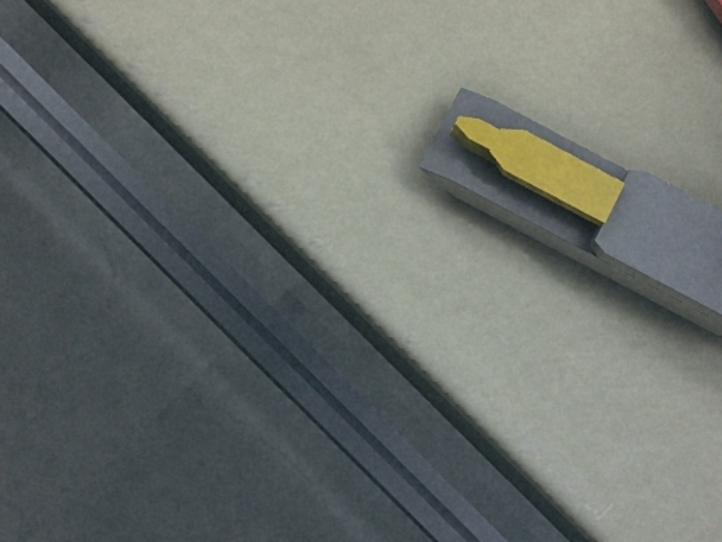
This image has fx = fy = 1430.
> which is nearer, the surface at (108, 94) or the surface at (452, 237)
surface at (452, 237)
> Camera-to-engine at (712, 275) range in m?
0.482
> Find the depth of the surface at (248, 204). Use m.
0.508
